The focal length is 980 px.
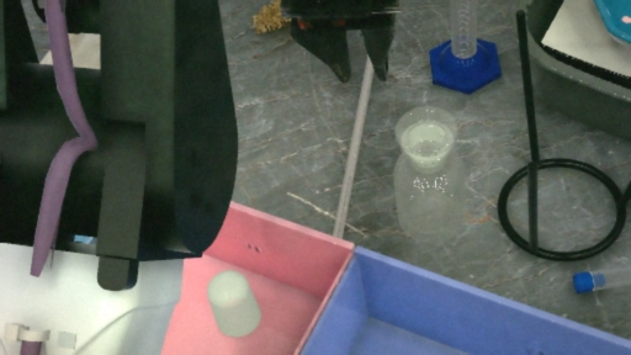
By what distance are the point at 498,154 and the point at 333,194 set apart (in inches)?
4.71

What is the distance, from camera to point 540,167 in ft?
2.200

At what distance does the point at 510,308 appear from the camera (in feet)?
1.740

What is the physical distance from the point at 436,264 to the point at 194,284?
0.162m

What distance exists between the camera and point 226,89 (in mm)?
360

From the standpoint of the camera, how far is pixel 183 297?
64.8 cm

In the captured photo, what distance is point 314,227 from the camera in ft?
2.204

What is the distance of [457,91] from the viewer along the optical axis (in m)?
0.730

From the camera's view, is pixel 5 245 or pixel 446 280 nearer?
pixel 5 245

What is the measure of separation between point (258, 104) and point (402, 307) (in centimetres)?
22.9

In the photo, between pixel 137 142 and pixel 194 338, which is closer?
pixel 137 142

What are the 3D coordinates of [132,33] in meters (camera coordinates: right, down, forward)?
(-0.059, -0.046, 0.314)

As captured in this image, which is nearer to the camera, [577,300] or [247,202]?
[577,300]

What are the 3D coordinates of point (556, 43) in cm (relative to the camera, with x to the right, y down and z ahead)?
(17.0, -9.4, 69.2)

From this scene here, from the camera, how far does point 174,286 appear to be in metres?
0.364

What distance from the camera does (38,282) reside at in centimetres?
33.6

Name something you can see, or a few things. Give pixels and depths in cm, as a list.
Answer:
- blue capped test tube (610, 277): 60.5 cm
- thin translucent rod (353, 149): 70.0 cm
- brown test tube brush (272, 15): 78.8 cm
- clear graduated cylinder (478, 57): 72.6 cm
- clear small glass bottle (440, 181): 60.8 cm
- black burner tripod (529, 104): 63.5 cm

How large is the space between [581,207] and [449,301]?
0.489 ft
